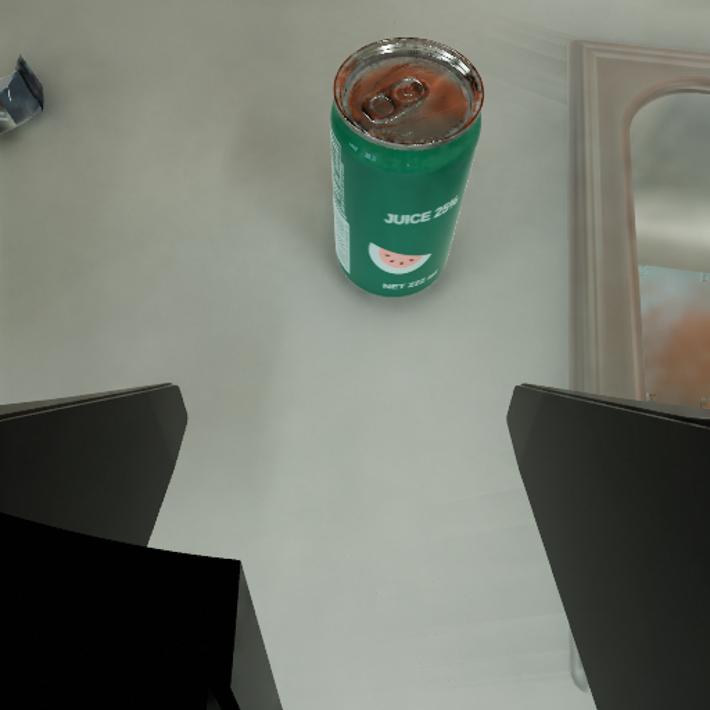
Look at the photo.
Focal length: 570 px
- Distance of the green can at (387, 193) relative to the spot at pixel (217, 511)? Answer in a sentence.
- I'd say 149mm.
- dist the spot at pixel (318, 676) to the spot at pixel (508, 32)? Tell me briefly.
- Best guess: 383mm.
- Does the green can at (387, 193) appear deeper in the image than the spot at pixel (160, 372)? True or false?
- false
